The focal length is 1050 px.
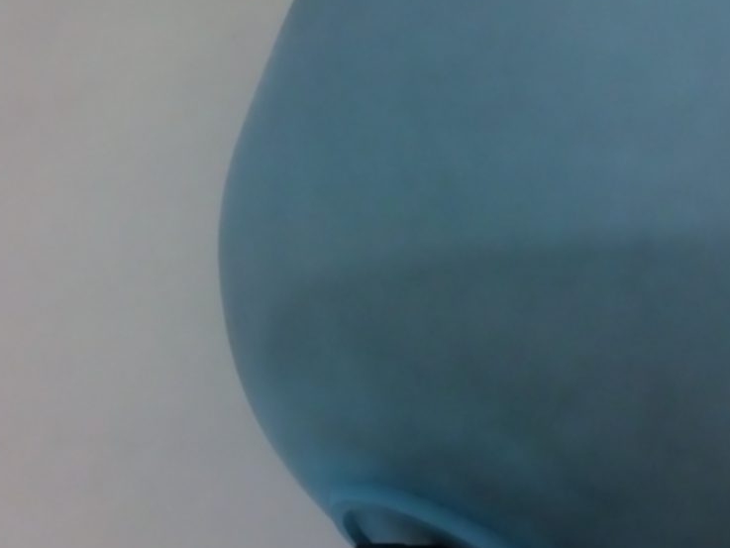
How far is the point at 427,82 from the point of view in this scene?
12.4 cm

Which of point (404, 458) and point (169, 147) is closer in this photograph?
point (404, 458)

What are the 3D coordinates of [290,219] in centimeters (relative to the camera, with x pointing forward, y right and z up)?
(13.7, -1.0, 0.7)

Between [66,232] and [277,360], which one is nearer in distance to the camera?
[277,360]

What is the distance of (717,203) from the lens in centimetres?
10.9

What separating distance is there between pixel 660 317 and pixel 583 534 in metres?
0.029

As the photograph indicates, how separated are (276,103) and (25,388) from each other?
24.8 centimetres

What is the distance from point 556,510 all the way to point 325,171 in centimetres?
5.0

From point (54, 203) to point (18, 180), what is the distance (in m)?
0.026

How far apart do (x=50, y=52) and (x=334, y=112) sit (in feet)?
1.011

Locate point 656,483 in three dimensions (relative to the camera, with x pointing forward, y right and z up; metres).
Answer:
(0.115, 0.032, -0.023)

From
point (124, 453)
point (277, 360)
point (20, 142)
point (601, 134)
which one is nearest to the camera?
point (601, 134)

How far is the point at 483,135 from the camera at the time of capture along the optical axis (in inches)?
4.65

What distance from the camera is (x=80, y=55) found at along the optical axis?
39.9cm

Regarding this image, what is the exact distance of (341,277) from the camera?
0.129 meters

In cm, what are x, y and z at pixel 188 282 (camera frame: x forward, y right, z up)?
(33.6, -5.6, -0.3)

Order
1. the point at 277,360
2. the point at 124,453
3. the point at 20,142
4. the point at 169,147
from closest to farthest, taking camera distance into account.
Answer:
the point at 277,360 → the point at 124,453 → the point at 169,147 → the point at 20,142

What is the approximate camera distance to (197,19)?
370 millimetres

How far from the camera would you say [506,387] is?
118mm

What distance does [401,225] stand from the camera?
123mm

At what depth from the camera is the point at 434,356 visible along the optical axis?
12.2 cm

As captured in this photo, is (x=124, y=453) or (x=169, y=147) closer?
(x=124, y=453)
